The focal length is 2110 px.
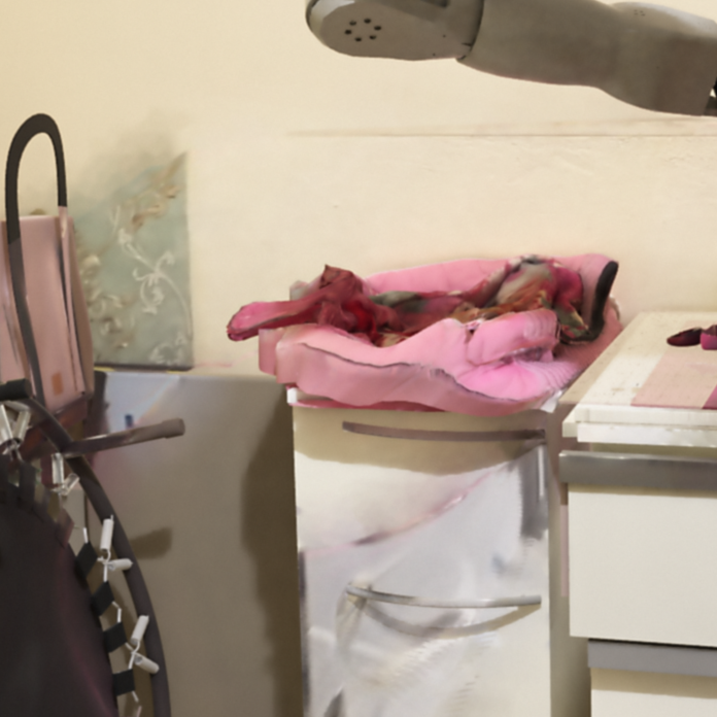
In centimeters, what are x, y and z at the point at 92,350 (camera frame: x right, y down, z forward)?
(-37.4, -1.1, 296.7)

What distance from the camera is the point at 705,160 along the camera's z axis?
2.720 m

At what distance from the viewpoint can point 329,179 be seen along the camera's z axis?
286.8 cm

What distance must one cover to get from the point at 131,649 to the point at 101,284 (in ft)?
1.688

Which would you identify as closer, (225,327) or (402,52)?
(402,52)

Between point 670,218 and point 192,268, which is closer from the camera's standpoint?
point 670,218

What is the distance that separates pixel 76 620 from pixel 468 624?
55.4 cm

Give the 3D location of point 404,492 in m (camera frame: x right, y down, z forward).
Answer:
(0.056, 0.163, 2.574)

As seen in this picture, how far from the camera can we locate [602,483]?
2.183 metres

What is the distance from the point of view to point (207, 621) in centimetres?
302.9

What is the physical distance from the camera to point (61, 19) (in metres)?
2.929

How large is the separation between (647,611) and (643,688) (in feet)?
0.318

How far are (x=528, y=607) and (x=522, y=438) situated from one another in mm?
216

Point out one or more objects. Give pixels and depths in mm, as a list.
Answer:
- pink pet bed (440, 374): 2434 mm
- pink scissors (716, 337): 2439 mm

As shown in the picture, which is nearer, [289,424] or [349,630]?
[349,630]

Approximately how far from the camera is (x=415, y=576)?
2.594m

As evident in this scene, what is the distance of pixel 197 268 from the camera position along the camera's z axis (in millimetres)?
2950

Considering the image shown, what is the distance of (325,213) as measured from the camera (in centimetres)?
288.0
